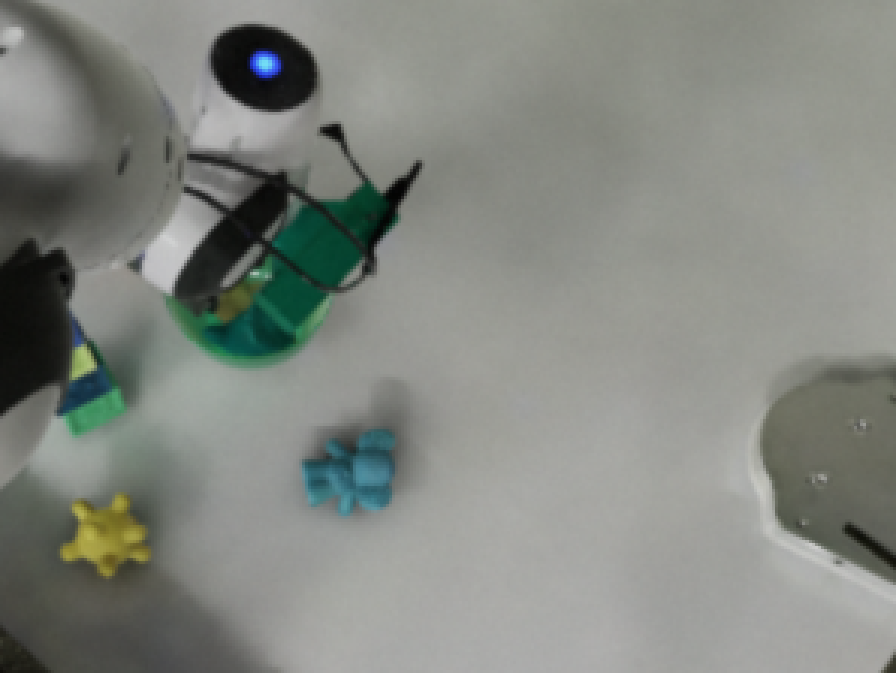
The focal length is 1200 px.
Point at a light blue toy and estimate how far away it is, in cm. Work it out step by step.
Location: (351, 469)
Edge pixels: (302, 472), (394, 472)
Size in pixels = 394 - 302 = 92 px
Real size: about 8.1 cm
Depth = focal length * real size / size in pixels = 1200 * 8.1 / 92 = 105.7 cm
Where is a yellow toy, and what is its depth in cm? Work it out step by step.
Location: (116, 544)
Edge pixels: (72, 540), (144, 529)
Size in pixels = sqrt((144 - 72)^2 + (540 - 529)^2) = 73 px
Real size: about 6.3 cm
Depth = focal length * real size / size in pixels = 1200 * 6.3 / 73 = 103.6 cm
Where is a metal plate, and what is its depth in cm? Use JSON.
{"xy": [849, 457], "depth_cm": 107.7}
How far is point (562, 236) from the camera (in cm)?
117.7
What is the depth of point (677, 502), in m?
1.080
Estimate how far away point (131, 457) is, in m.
1.085
